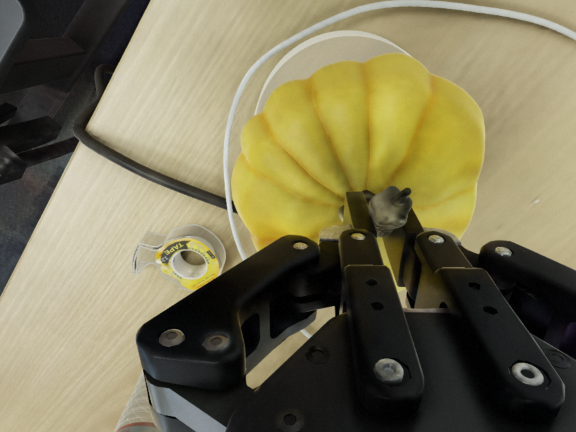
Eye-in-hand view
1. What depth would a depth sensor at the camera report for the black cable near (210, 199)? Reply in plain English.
It's about 309 mm away.
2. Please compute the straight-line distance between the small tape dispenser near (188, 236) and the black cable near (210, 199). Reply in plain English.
Just about 40 mm.
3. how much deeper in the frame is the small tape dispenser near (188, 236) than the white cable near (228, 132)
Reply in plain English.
Around 51 mm, I think.
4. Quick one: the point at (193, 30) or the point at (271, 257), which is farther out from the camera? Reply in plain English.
Looks like the point at (193, 30).
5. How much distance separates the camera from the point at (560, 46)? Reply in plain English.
I'd estimate 270 mm.
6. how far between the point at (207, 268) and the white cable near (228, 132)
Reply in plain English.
It's about 121 mm.
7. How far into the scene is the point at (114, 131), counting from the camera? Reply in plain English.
311 mm, roughly.
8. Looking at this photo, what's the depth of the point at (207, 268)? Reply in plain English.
339 mm from the camera.
